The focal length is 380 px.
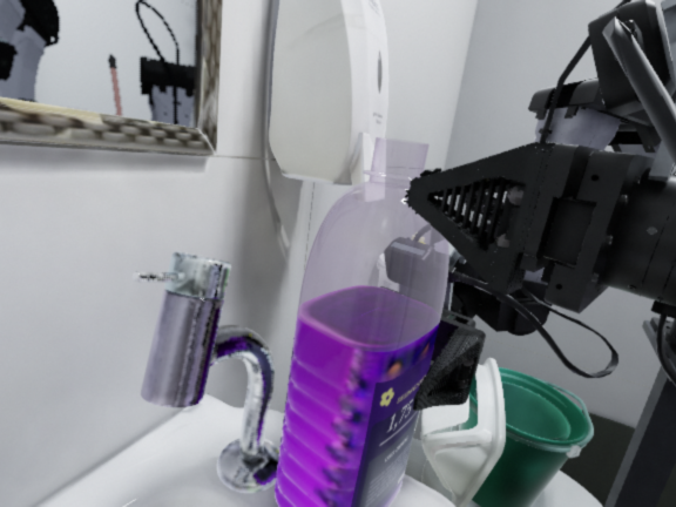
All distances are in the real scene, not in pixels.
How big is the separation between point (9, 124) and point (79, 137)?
37 mm

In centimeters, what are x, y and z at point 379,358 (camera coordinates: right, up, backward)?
(2.5, -6.4, -23.4)

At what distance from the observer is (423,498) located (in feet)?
1.11

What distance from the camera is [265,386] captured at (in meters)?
0.30

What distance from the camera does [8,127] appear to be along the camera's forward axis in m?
0.20

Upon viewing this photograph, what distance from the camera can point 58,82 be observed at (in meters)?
0.22

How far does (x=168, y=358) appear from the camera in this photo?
18.1cm

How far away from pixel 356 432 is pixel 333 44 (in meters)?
0.33

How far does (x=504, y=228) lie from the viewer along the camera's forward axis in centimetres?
18.0

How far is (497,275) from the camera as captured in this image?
176 mm

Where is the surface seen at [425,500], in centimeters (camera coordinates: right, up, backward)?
(7.6, -21.6, -33.8)

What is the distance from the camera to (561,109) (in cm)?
40.2

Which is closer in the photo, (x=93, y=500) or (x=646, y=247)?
(x=646, y=247)

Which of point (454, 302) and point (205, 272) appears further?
point (454, 302)

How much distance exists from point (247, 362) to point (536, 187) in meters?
0.21

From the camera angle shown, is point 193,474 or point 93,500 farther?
point 193,474

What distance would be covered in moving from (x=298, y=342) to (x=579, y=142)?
0.34 m
